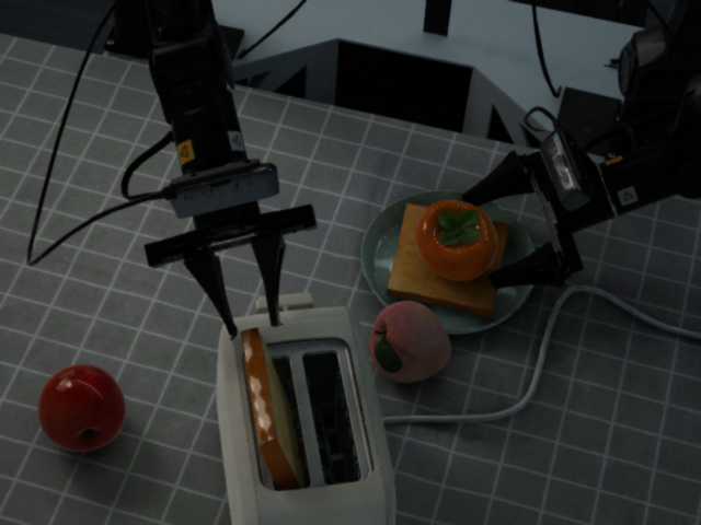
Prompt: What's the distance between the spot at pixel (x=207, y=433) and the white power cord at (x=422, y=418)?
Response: 0.21m

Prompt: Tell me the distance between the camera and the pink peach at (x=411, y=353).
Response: 1.37m

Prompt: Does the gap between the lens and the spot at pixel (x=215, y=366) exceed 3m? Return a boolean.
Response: false

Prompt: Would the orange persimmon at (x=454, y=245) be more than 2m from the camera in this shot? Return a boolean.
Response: false

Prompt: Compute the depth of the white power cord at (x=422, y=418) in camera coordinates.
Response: 1.39m

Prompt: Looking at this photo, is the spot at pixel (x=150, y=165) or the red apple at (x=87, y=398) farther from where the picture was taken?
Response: the spot at pixel (x=150, y=165)

